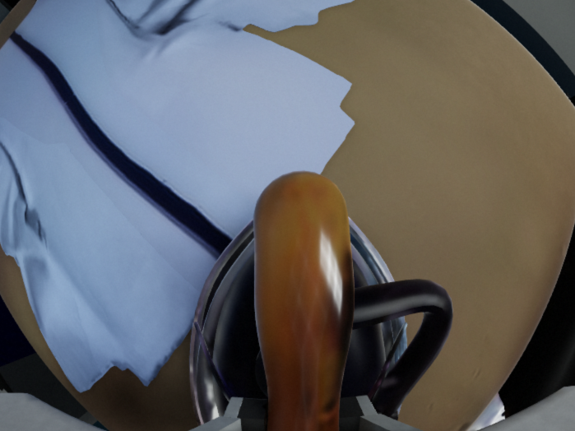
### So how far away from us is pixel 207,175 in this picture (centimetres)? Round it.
Approximately 22 cm.

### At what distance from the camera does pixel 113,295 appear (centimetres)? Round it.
The depth is 20 cm.

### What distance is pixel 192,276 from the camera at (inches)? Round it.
Somewhere near 8 in.

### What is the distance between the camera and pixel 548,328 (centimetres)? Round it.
Looks like 25 cm.

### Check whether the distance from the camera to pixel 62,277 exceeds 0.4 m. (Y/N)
N

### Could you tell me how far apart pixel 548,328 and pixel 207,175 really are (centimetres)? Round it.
Around 52 cm, point to point.

